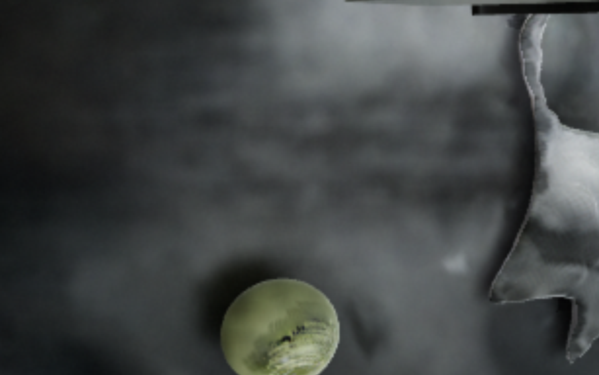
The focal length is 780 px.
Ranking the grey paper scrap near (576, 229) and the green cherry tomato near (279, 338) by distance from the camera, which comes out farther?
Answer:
the grey paper scrap
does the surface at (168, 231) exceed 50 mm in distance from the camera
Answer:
yes
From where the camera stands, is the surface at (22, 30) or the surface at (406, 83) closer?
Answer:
the surface at (22, 30)
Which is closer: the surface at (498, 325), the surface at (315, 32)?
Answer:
the surface at (315, 32)
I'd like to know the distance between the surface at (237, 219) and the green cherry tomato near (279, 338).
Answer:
23 mm
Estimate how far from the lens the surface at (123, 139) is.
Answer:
121 mm
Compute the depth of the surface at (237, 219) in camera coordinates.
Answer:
130 mm
